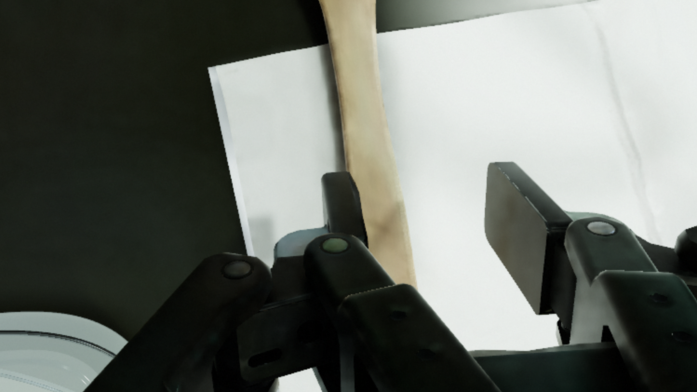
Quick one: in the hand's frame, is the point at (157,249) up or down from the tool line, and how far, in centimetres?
down by 3.7

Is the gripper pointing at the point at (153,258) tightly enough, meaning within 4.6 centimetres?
no

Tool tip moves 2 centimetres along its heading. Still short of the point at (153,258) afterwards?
yes

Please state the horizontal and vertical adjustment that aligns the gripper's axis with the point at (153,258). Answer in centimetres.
left by 7.9, down by 4.0

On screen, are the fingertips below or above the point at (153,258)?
above

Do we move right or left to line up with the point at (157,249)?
left

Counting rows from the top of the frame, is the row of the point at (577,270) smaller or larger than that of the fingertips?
larger

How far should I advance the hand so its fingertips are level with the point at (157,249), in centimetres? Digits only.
4.5

